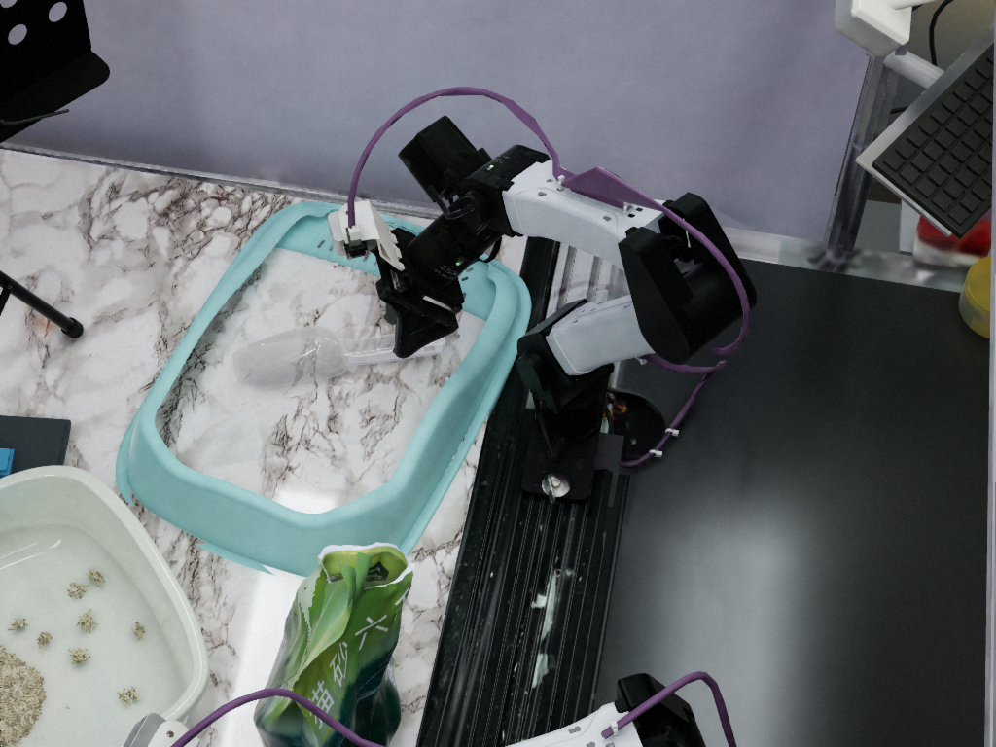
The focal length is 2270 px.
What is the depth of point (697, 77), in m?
2.39
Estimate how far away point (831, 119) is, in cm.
240.3
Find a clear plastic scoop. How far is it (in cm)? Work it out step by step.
Position in the image: (291, 364)
Endpoints: (311, 325), (320, 380)
Apparent span = √((320 - 311)² + (380 - 325)²) = 56 px
Physical span ≈ 5.8 cm
Depth = focal length × physical span / apparent span = 2270 × 5.8 / 56 = 235.1 cm
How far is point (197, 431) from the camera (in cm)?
235.0
